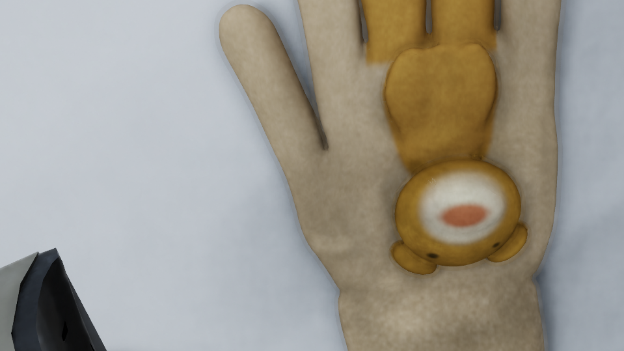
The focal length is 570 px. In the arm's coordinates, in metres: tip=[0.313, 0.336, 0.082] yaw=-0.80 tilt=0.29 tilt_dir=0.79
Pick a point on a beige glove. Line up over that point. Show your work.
Beige glove: pixel (472, 58)
Spot straight below the gripper: (403, 168)
Offset right in the image ≈ 0.022 m
Offset up in the image ≈ 0.036 m
Image right, in the arm's axes = (cos(yaw), sin(yaw)) = (cos(-0.80), sin(-0.80)) = (0.697, -0.717)
Image up, in the arm's axes = (-sin(yaw), cos(yaw)) = (0.717, 0.697)
Move = offset right * image right + offset up * image up = 0.022 * (0.697, -0.717) + 0.036 * (0.717, 0.697) = (0.041, 0.009) m
Goal = tip + move = (0.313, 0.336) + (0.041, 0.009) = (0.354, 0.345) m
Distance to move = sqrt(0.041^2 + 0.009^2) = 0.042 m
Already lined up (within 0.02 m)? 0.042 >= 0.02, so no
